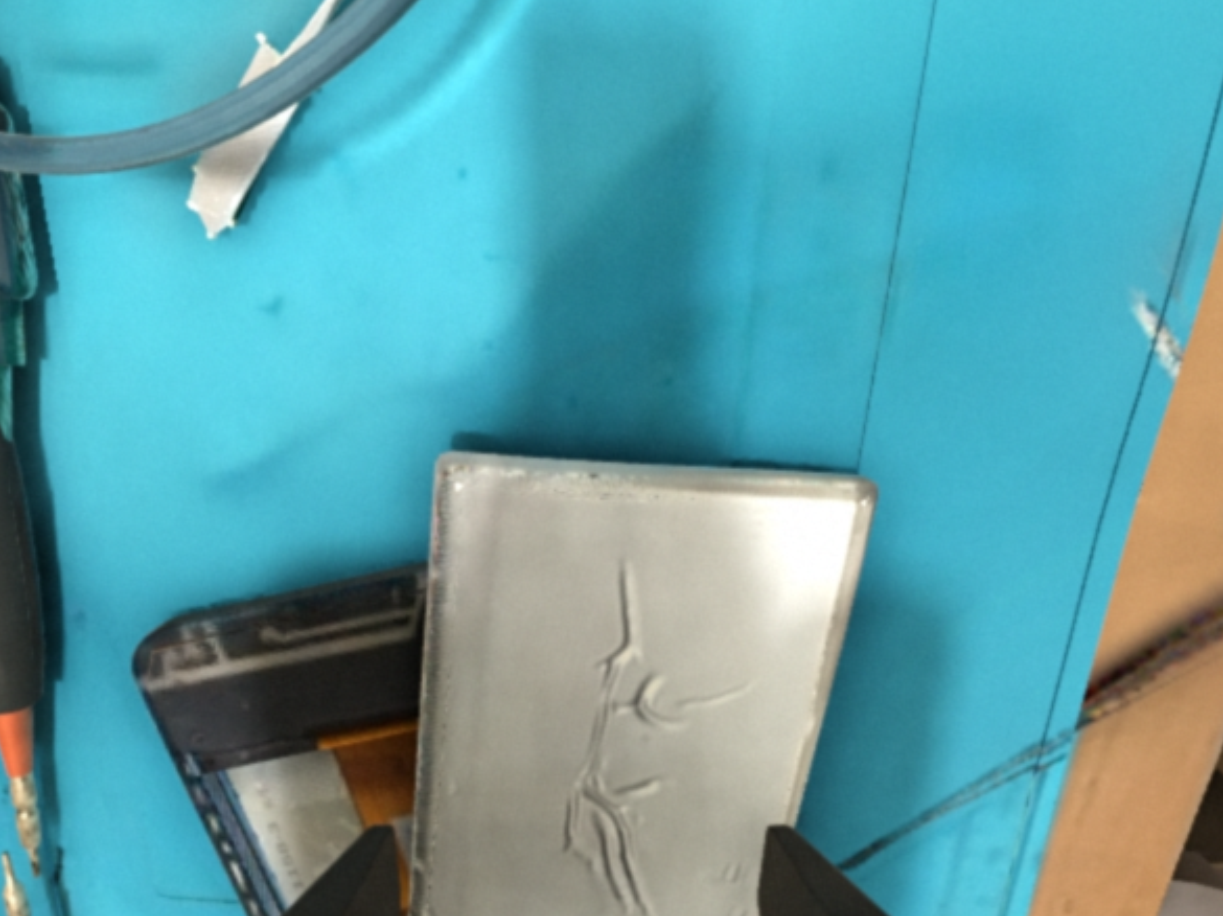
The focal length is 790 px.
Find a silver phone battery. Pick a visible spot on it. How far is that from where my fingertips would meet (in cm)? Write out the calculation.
Where the fingertips would meet: pixel (580, 865), depth ≈ 10.5 cm
Silver phone battery: pixel (655, 691), depth ≈ 11.5 cm
Ahead = object depth - fingertip depth = 11.5 - 10.5 = 1.0 cm
Right of the fingertips ≈ 1.1 cm
Down from the fingertips ≈ -2.1 cm
Distance = √(ahead² + right² + down²) = √(1.0² + 1.1² + (-2.1)²) = 2.6 cm
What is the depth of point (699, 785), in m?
0.12
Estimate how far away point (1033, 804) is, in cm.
13.2
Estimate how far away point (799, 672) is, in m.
0.12
